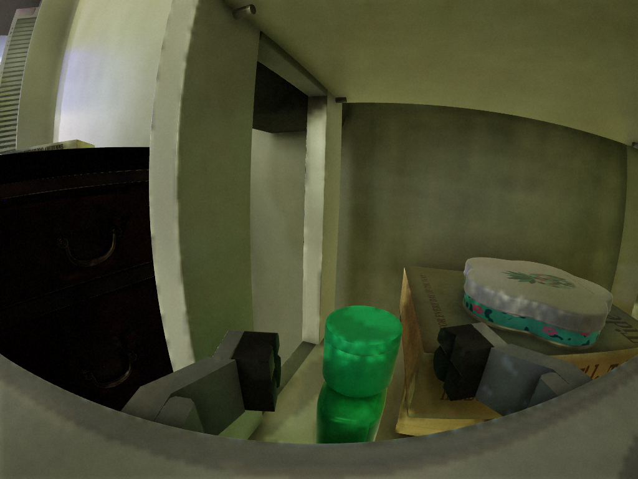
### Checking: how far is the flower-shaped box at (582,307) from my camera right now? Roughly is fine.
About 4 in.

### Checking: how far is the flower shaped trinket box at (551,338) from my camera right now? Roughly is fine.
About 4 in.

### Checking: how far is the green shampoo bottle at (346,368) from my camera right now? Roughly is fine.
About 3 in.

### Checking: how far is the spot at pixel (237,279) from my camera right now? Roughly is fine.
About 5 in.

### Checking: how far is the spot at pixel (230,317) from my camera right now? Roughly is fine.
About 4 in.

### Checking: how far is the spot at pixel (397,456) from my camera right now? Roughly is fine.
About 1 in.

